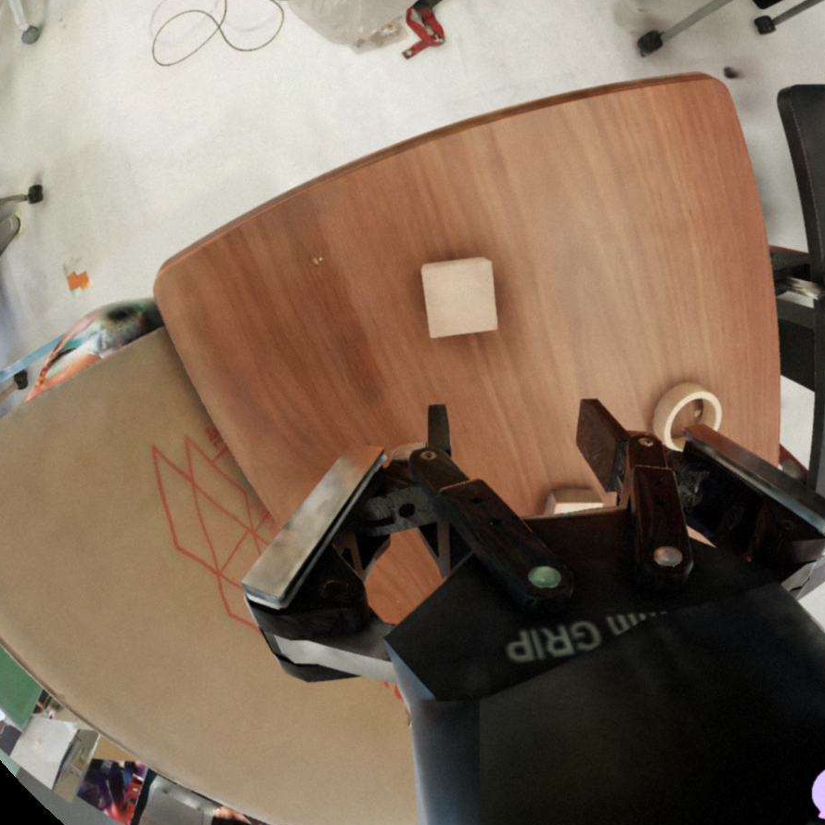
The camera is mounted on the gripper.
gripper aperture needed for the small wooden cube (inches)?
The true width of the small wooden cube is 1in.

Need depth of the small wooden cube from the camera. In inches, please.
Along the camera's viewing axis, the small wooden cube is 7in out.

